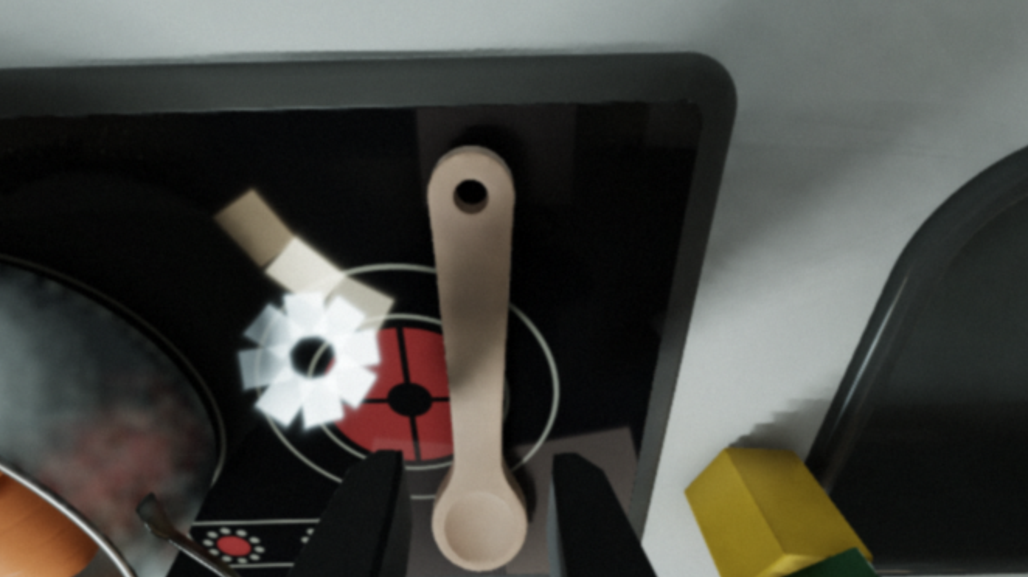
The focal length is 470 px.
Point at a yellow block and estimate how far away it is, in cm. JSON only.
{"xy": [763, 517], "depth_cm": 13.7}
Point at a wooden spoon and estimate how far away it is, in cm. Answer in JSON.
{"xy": [474, 520], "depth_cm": 16.6}
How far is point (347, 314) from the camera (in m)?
0.126
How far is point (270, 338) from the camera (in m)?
0.130
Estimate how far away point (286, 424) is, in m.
0.146
